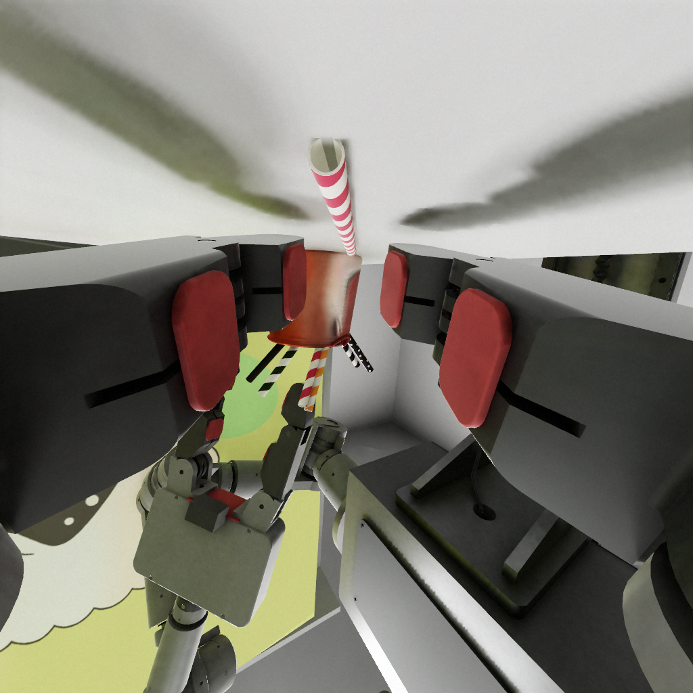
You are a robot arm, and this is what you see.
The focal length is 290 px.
As the crow flies, the point at x=321, y=315 to the dark green striped straw @ x=275, y=371 is 0.079 meters.
The estimated depth of the dark green striped straw @ x=275, y=371 from the camera is 0.312 meters.
The range from the camera to the point at x=205, y=570 is 0.358 meters.
Comparing the point at x=218, y=392 and the point at x=392, y=568, the more distant object is the point at x=392, y=568.
The point at x=321, y=315 sits 0.310 meters from the camera.
